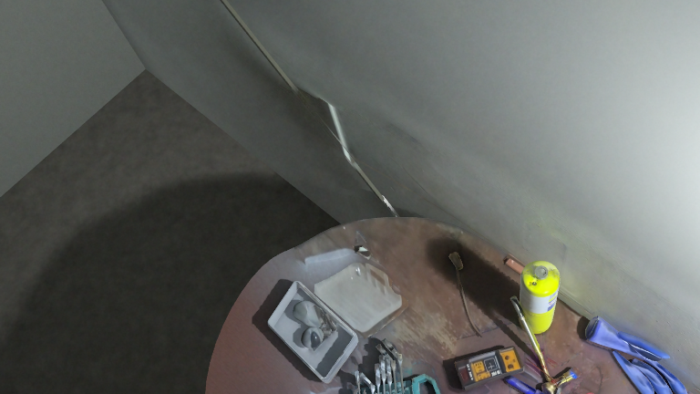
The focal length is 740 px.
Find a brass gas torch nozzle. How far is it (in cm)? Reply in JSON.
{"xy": [572, 373], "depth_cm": 149.4}
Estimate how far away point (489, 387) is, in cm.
153.8
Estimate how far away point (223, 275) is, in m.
2.615
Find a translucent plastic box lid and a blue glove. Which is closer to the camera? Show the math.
Translucent plastic box lid: at (361, 294), depth ≈ 166.9 cm
Blue glove: at (619, 339), depth ≈ 149.8 cm
Compare the depths: 149.8 < 166.9
Answer: blue glove
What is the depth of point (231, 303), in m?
2.559
